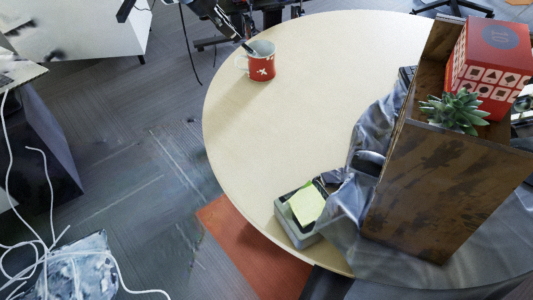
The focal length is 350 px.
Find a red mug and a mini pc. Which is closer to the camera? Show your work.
Red mug: at (260, 70), depth ≈ 105.8 cm
Mini pc: at (301, 229), depth ≈ 72.0 cm
Compare the depths: 72.0 < 105.8
Closer: mini pc
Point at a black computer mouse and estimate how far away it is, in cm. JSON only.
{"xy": [367, 164], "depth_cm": 84.7}
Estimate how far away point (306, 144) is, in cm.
93.0
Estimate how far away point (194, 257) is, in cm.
149.7
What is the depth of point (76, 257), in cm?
140.2
